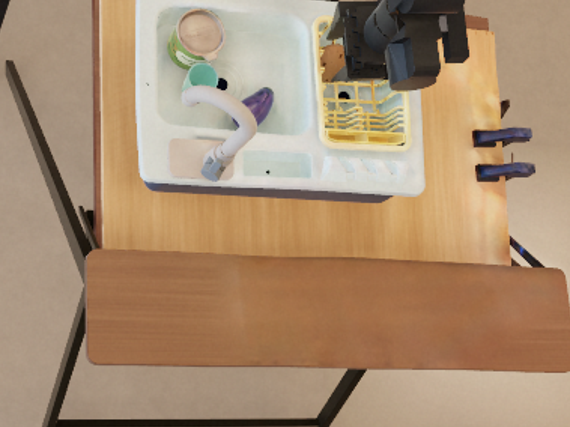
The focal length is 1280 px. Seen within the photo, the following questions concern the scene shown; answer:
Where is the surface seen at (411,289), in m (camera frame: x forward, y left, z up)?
(1.661, -0.164, -0.099)

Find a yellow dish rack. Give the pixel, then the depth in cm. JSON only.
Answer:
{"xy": [340, 137], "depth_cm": 173.0}

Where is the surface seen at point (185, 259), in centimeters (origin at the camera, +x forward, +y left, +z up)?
(156.7, 12.2, -5.6)

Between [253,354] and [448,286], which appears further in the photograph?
[448,286]

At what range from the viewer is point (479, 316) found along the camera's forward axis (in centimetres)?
168.4

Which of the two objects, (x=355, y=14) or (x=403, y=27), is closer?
(x=403, y=27)

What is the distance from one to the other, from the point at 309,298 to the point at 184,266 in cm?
16.6

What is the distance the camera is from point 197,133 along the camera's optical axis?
162.6 centimetres

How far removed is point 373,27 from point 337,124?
0.569 ft

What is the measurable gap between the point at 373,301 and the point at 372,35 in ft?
1.10

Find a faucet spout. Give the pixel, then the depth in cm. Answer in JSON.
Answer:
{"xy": [245, 116], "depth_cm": 145.7}

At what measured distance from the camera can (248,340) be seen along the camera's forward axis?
1569 millimetres

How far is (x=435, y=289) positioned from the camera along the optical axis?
1672 mm

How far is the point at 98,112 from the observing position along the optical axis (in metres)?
1.69

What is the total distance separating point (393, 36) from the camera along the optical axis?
1584mm

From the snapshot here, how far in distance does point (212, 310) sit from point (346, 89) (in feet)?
1.31

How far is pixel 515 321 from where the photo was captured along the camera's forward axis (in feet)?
5.58

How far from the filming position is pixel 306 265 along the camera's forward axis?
1.62 meters
